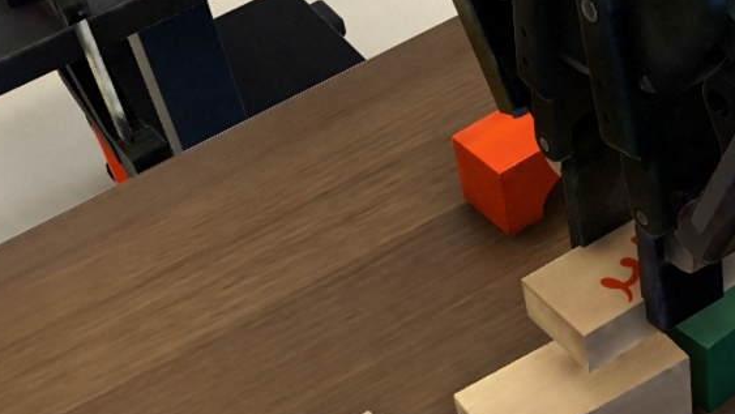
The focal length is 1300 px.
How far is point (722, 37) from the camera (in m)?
0.263
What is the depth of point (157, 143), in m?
0.604
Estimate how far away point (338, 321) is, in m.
0.449
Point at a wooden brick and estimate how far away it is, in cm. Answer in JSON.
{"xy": [585, 291], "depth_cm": 34.8}
